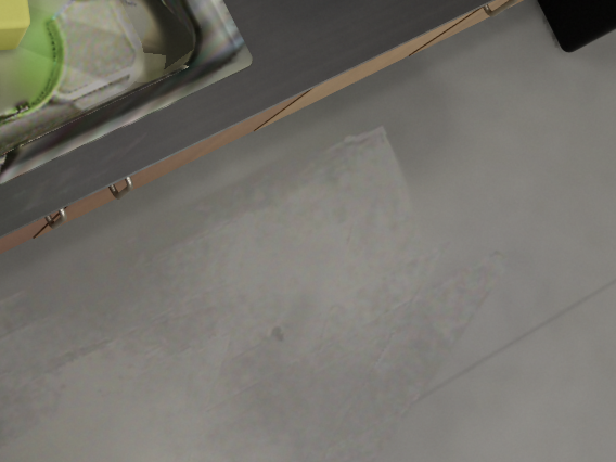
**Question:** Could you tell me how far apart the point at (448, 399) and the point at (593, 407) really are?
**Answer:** 1.1 feet.

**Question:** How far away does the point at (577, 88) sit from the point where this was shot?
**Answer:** 10.5 feet.

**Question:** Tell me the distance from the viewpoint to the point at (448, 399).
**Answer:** 9.8 feet.

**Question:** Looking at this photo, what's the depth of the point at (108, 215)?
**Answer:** 9.2 feet.

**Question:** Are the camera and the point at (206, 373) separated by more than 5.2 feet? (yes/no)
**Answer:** Yes.

